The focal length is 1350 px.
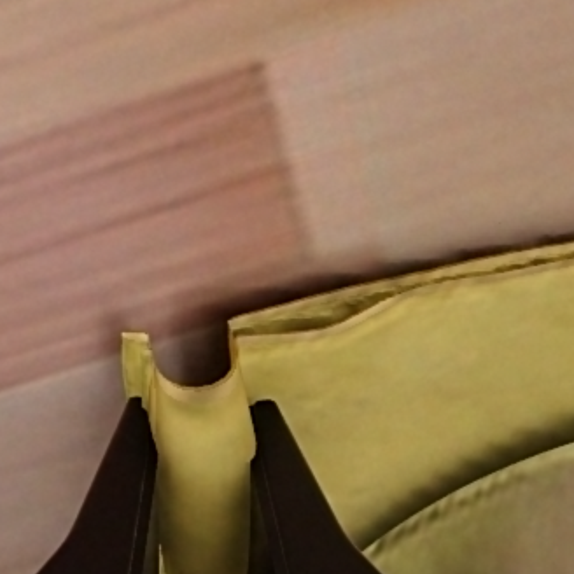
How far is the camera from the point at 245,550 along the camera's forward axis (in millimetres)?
129

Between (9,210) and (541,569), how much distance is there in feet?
0.216

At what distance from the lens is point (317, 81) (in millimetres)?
125

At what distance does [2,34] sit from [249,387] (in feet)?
0.140

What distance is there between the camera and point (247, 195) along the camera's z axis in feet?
0.434

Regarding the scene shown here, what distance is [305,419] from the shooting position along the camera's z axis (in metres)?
0.142

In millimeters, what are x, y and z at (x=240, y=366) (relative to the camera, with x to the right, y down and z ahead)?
(-5, 8, 132)

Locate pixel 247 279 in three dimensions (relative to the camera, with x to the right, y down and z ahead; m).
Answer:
(-0.004, -0.001, 0.140)

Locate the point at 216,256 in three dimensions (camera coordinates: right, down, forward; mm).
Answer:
(-7, -3, 137)

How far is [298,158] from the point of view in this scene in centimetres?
13.1

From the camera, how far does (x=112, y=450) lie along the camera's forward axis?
0.126m

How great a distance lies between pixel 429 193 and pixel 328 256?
0.040ft

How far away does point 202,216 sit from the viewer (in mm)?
133

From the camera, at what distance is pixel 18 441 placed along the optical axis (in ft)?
0.491

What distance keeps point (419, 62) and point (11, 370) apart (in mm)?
53

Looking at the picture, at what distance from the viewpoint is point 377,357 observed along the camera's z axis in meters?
0.140
